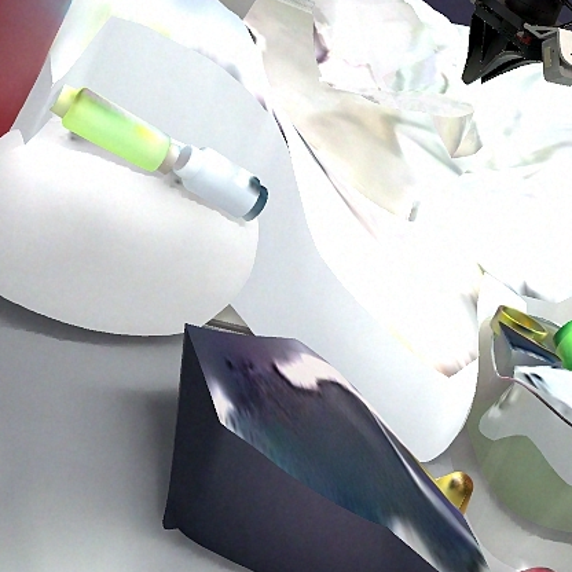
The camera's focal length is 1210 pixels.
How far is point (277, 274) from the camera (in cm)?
100.9
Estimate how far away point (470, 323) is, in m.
1.085
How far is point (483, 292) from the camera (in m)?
1.149
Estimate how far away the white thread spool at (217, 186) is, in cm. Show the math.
Actual size ≈ 3.5 cm
Edge pixels: (209, 201), (232, 161)
Size in pixels = √((232 - 209)² + (201 - 161)²) = 46 px
Distance = focal length · actual size / size in pixels = 1210 · 3.5 / 46 = 92.1 cm
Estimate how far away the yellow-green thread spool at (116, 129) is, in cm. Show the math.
Actual size ≈ 9.3 cm
Edge pixels: (57, 97), (175, 161)
Size in pixels = √((175 - 57)² + (161 - 97)²) = 134 px
Distance = focal length · actual size / size in pixels = 1210 · 9.3 / 134 = 84.0 cm
